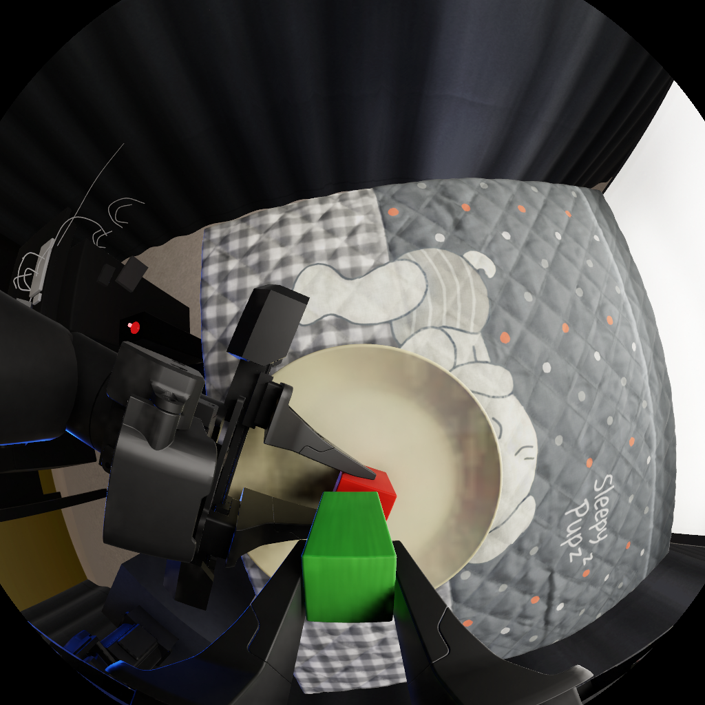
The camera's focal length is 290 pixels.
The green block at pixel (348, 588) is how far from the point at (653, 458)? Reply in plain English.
From the point at (653, 458) to the green block at pixel (348, 588) it is 365 mm.
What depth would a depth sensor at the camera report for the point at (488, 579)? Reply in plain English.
Measured from the camera, the point at (488, 579) is 177 mm away.
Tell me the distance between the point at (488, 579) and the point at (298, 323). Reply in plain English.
Going straight from the point at (488, 579) to the point at (298, 323) covers 256 mm.
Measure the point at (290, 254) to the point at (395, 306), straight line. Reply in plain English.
The distance of the point at (290, 254) from the point at (395, 306) is about 99 mm.
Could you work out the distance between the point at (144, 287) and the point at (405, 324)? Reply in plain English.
In the real scene, the point at (144, 287) and the point at (405, 324) are separated by 884 mm, point to point.
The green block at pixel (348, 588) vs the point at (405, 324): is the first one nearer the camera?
Yes
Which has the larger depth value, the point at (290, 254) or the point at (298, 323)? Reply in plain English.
Given the point at (290, 254) and the point at (298, 323), the farther one from the lens is the point at (290, 254).
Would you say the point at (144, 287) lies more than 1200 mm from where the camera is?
No
